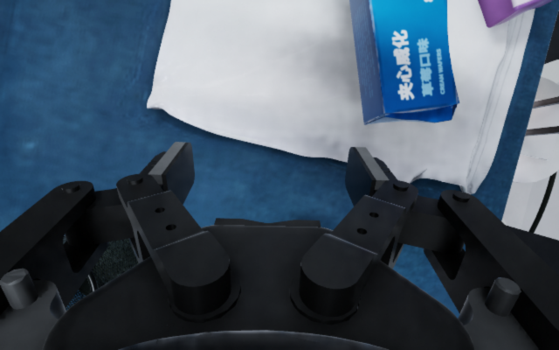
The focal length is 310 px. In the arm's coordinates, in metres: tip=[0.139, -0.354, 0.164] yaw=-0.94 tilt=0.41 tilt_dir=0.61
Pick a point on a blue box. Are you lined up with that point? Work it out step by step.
Blue box: at (423, 70)
Spot straight below the gripper: (269, 158)
Offset right in the picture: about 0.101 m
Offset up in the picture: about 0.061 m
Picture right, in the arm's axes = (cos(yaw), sin(yaw)) = (cos(-0.94), sin(-0.94)) = (0.590, -0.808)
Picture up, in the arm's axes = (-sin(yaw), cos(yaw)) = (0.808, 0.590)
Move = offset right * picture right + offset up * picture up = 0.101 * (0.590, -0.808) + 0.061 * (0.808, 0.590) = (0.109, -0.046) m
New position = tip + move = (0.139, -0.354) + (0.109, -0.046) = (0.248, -0.400) m
Length of the move = sqrt(0.109^2 + (-0.046)^2) = 0.118 m
Lined up (within 0.02 m)? 0.118 >= 0.02, so no
